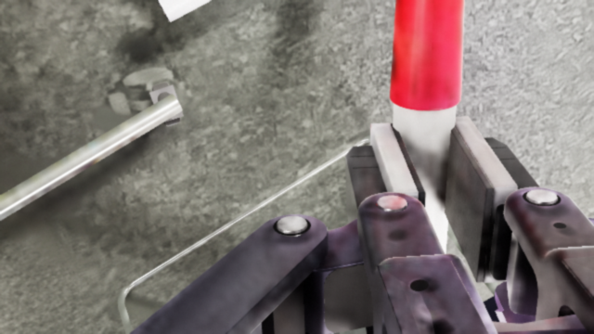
[request] How far is the spot at [564, 153] from me, looking through this camera? Answer in a sentence.
[reply] I'd estimate 115.1 cm.
[request] How distant is the spot at [3, 223] from the spot at [341, 251]? Answer in a sentence.
[reply] I get 89.6 cm.
[request] What's the range from the camera to the spot at [341, 251]? Tell me briefly.
[reply] 12.0 cm, roughly.
[request] Between the spot at [532, 108] and the spot at [564, 153], what's the distance? Tell me briefly.
[reply] Roughly 11.7 cm in a straight line.
[request] How far from the camera would you say the spot at [22, 61] is? Answer in a sentence.
[reply] I'd estimate 84.4 cm.
[request] I want the one farther from the camera, the spot at [323, 0] or the spot at [532, 108]. Tell me briefly.
[reply] Probably the spot at [532, 108].
[request] I want to know how far the spot at [3, 223] is from the camera. Tell me briefly.
[reply] Roughly 92.0 cm from the viewpoint.
[request] Estimate how far from the lens the spot at [226, 211] is. Answer in a sentence.
[reply] That's 101.1 cm.
